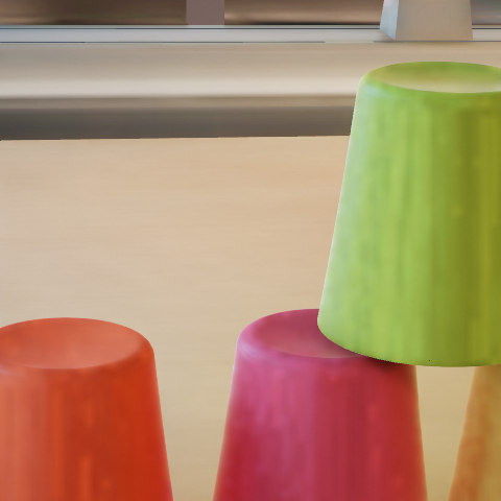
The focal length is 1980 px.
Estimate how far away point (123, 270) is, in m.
0.943
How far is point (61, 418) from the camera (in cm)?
57.7
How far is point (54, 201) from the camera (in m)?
1.057
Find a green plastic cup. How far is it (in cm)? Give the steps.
Location: (453, 289)
Endpoints: (437, 61), (437, 366)
Apparent size = 366 − 61 = 305 px
Real size ≈ 9.6 cm
Distance from the camera = focal length × real size / apparent size = 1980 × 9.6 / 305 = 62.3 cm
